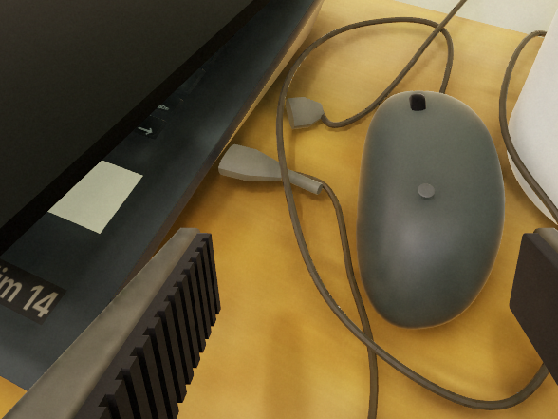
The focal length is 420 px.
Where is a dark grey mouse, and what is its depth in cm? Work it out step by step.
Location: (440, 222)
Edge pixels: (357, 209), (504, 209)
Size in pixels = 504 - 357 = 147 px
Actual size ≈ 5.4 cm
Depth = focal length · actual size / size in pixels = 420 · 5.4 / 147 = 15.4 cm
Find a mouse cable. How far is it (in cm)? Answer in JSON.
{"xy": [502, 402], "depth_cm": 13.6}
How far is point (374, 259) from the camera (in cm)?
14.9
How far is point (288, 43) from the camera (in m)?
0.205
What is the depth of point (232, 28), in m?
0.159
